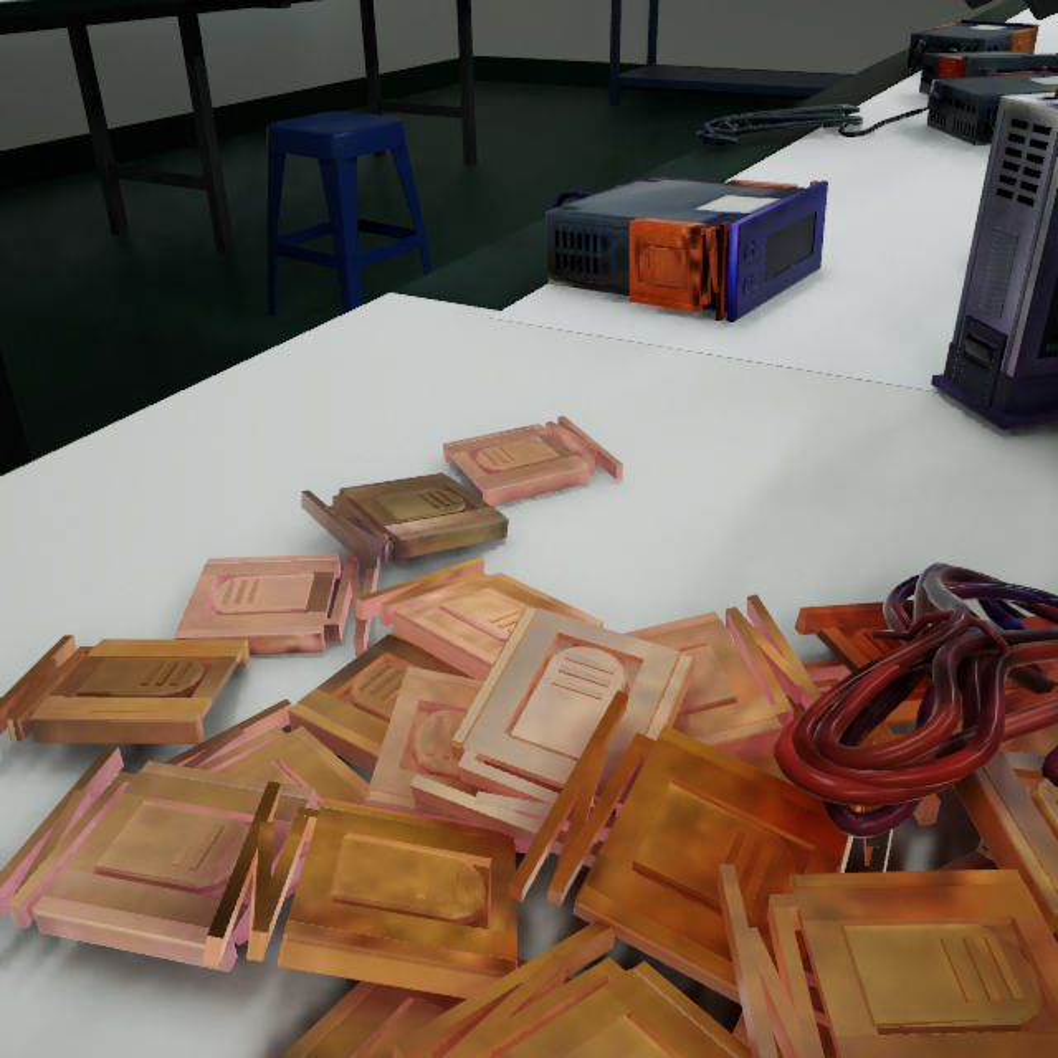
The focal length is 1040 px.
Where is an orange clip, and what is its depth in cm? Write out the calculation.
Pixel: (428, 923)
Edges: (233, 872), (515, 908)
Apparent size = sqrt((515 - 233)^2 + (908 - 872)^2) = 284 px
Real size: about 3.6 cm
Depth = focal length * real size / apparent size = 1040 * 3.6 / 284 = 13.2 cm
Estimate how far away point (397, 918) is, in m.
0.13
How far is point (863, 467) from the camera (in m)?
0.26
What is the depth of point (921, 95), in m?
0.79
